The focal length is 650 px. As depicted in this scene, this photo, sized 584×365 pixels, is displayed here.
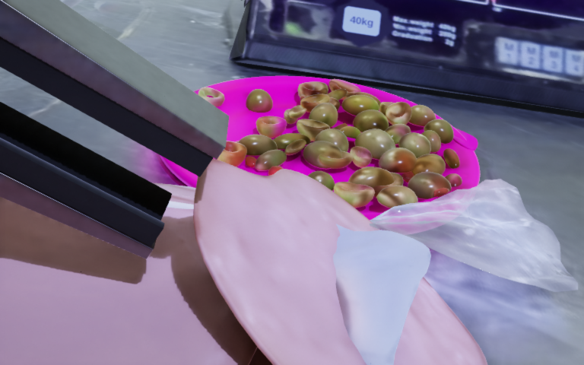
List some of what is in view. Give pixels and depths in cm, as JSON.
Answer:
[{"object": "olive", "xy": [263, 102], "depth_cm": 39.6}, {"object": "ham slice", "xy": [267, 261], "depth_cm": 19.7}, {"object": "white sheet", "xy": [391, 268], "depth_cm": 21.3}, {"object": "crumpled cling film", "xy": [522, 249], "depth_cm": 27.8}]

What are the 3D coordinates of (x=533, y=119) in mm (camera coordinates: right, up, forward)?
(174, 46, 469)

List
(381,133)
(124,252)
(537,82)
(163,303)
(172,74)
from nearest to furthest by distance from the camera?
(163,303) < (124,252) < (381,133) < (172,74) < (537,82)

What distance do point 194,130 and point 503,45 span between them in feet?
1.172

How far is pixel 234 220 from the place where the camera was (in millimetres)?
201

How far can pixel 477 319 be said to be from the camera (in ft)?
0.858

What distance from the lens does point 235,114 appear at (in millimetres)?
390

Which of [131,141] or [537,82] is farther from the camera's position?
[537,82]

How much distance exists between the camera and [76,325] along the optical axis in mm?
187

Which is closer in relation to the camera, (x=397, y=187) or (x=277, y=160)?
(x=397, y=187)

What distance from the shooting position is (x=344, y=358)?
18.3 cm

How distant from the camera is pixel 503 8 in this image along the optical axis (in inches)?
18.78

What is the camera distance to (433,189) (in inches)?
12.63

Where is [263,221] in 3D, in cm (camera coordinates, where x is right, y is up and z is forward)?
(-0.9, -1.3, 21.2)

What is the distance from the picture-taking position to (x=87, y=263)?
21.2 centimetres

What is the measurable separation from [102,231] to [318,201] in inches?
3.74

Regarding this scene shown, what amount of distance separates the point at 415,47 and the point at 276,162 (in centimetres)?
18.3

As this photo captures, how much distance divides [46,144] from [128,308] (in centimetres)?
5.4
